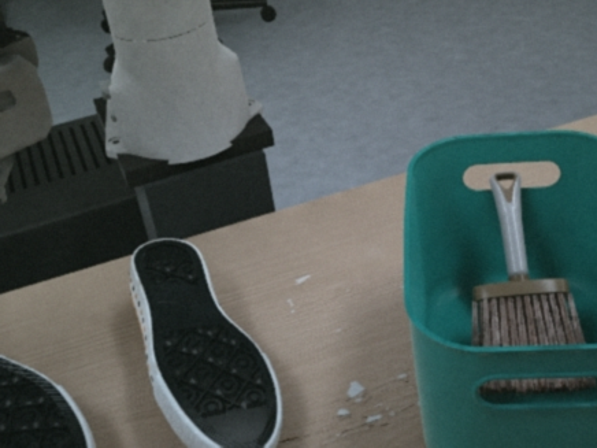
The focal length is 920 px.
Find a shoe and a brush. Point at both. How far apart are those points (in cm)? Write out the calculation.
Shoe: at (185, 369), depth ≈ 67.4 cm
Brush: at (547, 321), depth ≈ 69.1 cm
Difference in the image plane ≈ 27.1 cm
Depth difference = 69.1 - 67.4 = 1.7 cm
Total distance = √(difference in the image plane² + depth difference²) = √(27.1² + 1.7²) = 27.2 cm
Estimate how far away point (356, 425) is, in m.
0.685
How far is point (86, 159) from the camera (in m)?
1.250
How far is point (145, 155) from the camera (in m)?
1.016
